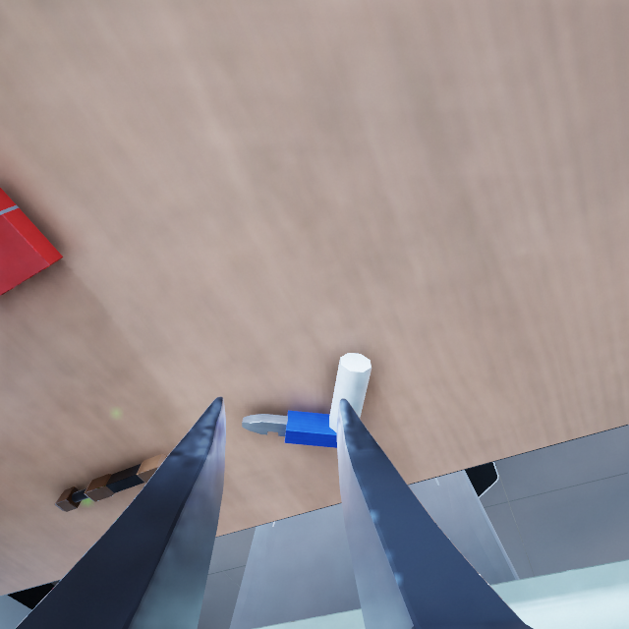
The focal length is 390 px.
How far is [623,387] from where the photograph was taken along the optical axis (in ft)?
0.537

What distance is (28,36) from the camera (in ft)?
0.349

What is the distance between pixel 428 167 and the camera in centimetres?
12.1

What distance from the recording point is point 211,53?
0.108m

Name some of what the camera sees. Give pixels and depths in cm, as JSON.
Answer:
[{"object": "stick", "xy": [134, 479], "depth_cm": 18.8}, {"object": "blue block", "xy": [306, 434], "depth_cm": 16.4}]

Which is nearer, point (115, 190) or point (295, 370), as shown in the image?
point (115, 190)

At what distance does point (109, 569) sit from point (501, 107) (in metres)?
0.143

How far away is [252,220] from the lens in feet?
0.429

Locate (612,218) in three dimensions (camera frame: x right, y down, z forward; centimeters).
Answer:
(9.9, -3.2, 12.8)

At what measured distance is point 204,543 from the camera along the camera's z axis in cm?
8.6

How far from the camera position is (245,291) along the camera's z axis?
0.474ft

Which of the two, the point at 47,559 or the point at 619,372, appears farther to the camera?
the point at 47,559

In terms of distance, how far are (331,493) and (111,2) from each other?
0.695 feet

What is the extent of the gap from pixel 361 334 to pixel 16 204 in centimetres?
12.7

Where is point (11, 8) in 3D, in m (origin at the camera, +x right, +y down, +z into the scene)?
(-0.081, -0.082, 0.103)

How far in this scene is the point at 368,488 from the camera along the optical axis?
78mm

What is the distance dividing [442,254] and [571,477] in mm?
1555

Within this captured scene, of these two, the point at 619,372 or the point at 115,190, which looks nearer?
the point at 115,190
